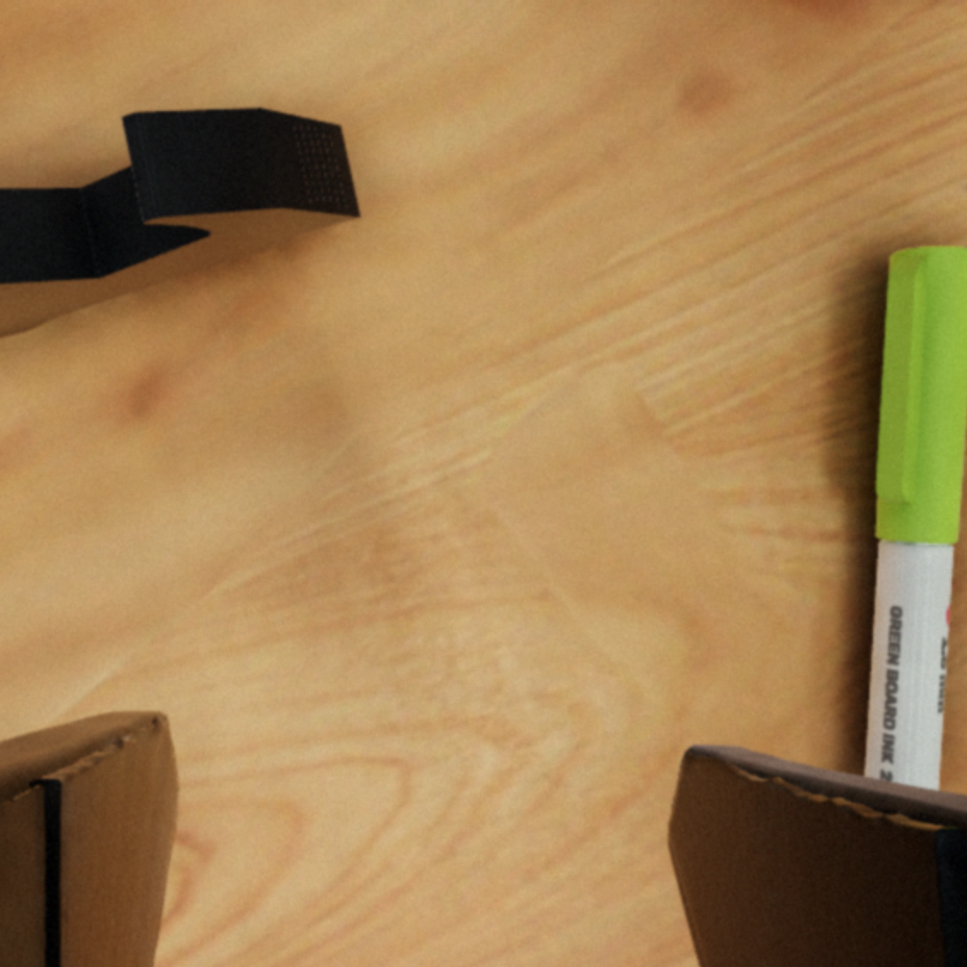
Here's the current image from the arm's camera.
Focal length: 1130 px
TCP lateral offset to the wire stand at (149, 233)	3.7 cm left.
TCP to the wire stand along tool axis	8.1 cm.
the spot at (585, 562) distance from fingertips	8.1 cm.
